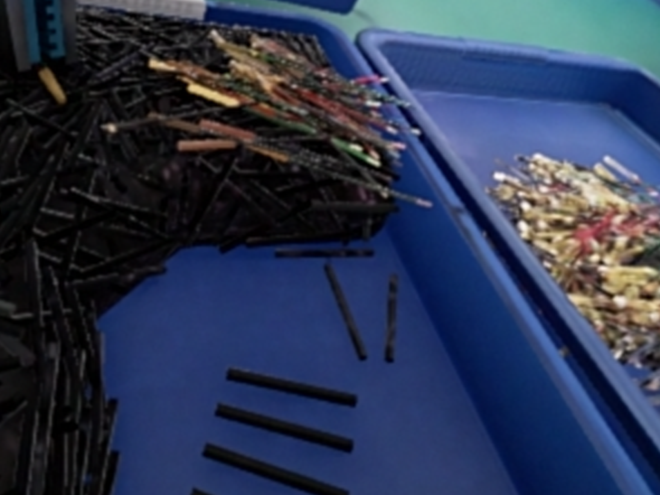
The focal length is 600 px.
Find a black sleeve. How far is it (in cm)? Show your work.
Pixel: (314, 437)
Edges: (214, 408), (353, 447)
Apparent span = √((353 − 214)² + (447 − 408)²) = 144 px
Real span ≈ 3.0 cm
Depth = focal length × real span / apparent span = 600 × 3.0 / 144 = 12.5 cm
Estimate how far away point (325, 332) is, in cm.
15.1
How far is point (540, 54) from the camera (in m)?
0.29
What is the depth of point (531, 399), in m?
0.13
